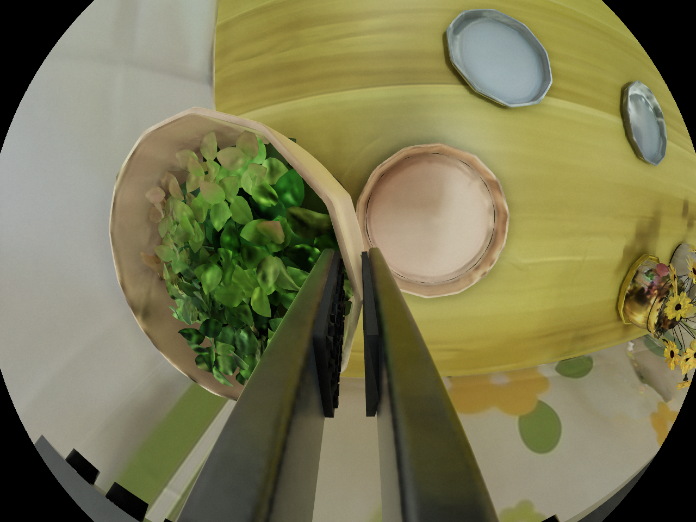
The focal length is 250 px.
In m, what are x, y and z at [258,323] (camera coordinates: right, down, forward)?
(-0.042, 0.030, 0.112)

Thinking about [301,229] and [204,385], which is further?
[204,385]

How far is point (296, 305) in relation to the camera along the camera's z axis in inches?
1.95

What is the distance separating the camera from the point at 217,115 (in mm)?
63

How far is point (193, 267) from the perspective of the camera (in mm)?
110

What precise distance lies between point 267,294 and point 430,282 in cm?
18.6

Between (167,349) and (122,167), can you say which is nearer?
(122,167)

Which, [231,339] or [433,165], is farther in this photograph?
[433,165]

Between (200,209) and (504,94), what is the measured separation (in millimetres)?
258

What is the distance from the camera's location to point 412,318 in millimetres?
44

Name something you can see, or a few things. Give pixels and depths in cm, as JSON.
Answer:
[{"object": "pink saucer", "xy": [445, 198], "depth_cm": 21.0}, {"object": "blue saucer", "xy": [486, 38], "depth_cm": 14.6}]

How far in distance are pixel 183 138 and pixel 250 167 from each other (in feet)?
0.146

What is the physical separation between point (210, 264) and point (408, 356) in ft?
0.275

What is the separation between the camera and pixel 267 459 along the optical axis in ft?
0.061

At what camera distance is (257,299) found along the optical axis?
8.5 cm

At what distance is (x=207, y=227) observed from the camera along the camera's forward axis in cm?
10.7

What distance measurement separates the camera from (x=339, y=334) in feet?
0.216

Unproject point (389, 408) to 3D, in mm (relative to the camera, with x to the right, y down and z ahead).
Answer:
(5, 19, 28)
